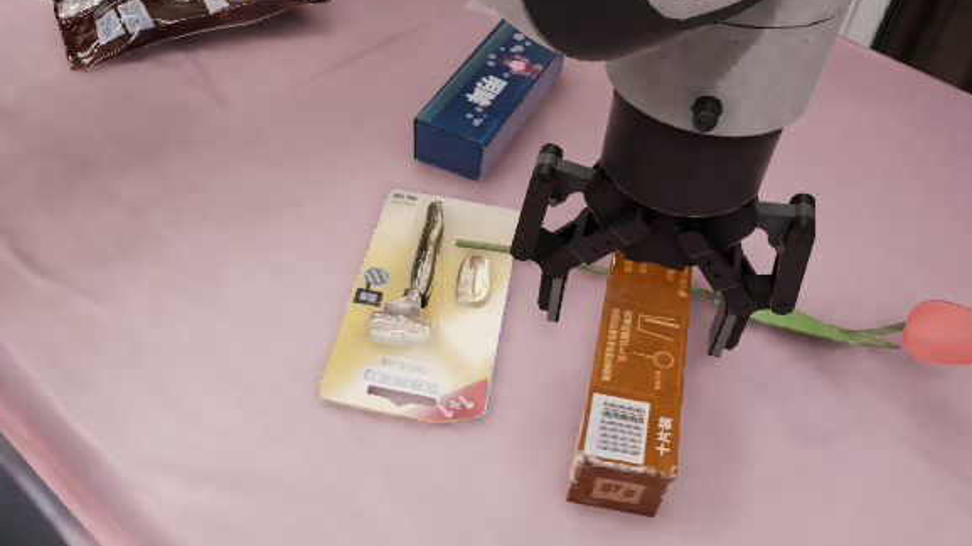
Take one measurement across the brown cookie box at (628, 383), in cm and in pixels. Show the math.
Actual size ~ 4.9 cm
Edge pixels: (589, 376), (683, 394)
Apparent size = sqrt((683 - 589)**2 + (394 - 376)**2) = 96 px
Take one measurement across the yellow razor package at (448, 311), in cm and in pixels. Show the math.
Actual size ~ 9.8 cm
Edge pixels: (350, 293), (503, 322)
Apparent size = sqrt((503 - 350)**2 + (322 - 293)**2) = 156 px
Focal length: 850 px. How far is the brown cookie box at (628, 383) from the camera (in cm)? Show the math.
Depth = focal length * actual size / apparent size = 850 * 4.9 / 96 = 43.4 cm
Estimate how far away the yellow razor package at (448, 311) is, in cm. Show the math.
Depth = focal length * actual size / apparent size = 850 * 9.8 / 156 = 53.4 cm
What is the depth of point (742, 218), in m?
0.398
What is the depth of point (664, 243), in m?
0.420
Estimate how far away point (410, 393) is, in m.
0.489
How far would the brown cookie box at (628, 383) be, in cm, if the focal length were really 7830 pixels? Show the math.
Depth = focal length * actual size / apparent size = 7830 * 4.9 / 96 = 399.7 cm
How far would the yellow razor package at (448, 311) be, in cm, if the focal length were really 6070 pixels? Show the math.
Depth = focal length * actual size / apparent size = 6070 * 9.8 / 156 = 381.3 cm
